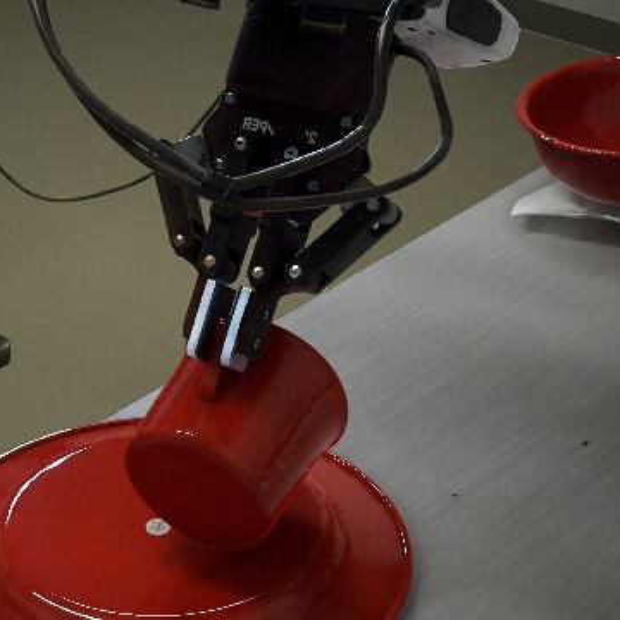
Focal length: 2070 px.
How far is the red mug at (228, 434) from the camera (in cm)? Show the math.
Actual size ≈ 11.2 cm
Edge pixels: (163, 520), (301, 339)
Size in the image = √((301 - 163)² + (520 - 339)²) = 228 px
Distance from the camera = focal length · actual size / size in the image = 2070 · 11.2 / 228 = 101.7 cm
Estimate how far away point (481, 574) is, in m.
1.05
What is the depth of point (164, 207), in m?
1.00
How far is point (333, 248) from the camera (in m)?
0.96
